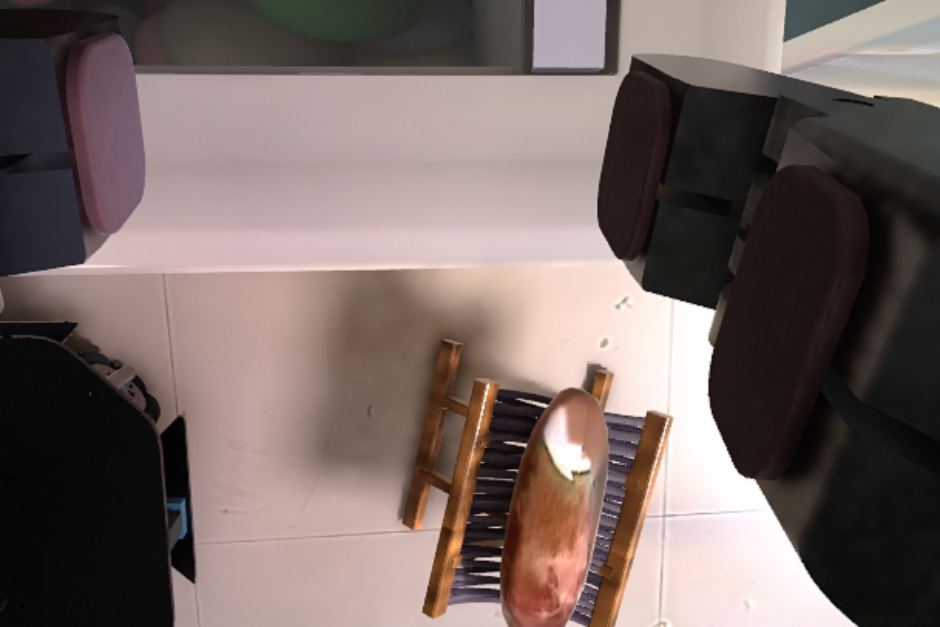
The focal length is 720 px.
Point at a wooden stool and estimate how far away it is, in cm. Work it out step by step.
Pixel: (480, 423)
Edges: (443, 614), (494, 381)
Size in the image = √((494 - 443)² + (614 - 381)²) = 239 px
Physical size ≈ 31.7 cm
Depth = focal length · physical size / size in the image = 720 · 31.7 / 239 = 95.5 cm
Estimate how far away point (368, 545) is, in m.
1.205
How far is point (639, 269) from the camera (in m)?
0.122
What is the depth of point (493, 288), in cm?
113.5
